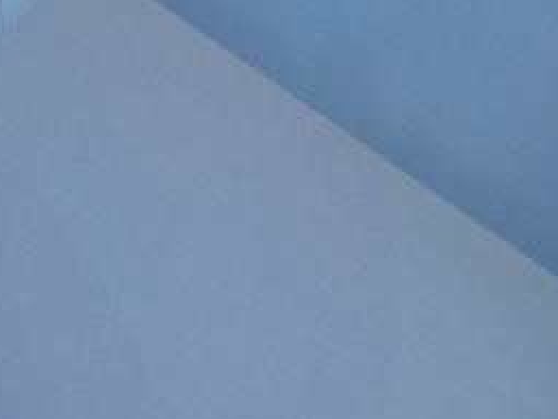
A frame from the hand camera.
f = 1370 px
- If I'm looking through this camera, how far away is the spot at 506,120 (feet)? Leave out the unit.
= 4
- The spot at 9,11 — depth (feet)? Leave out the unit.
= 4
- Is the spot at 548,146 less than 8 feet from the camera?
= yes
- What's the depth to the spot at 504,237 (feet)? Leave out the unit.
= 4
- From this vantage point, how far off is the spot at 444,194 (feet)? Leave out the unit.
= 4
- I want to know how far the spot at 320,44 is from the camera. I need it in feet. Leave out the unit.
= 4
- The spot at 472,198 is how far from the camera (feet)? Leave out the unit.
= 4
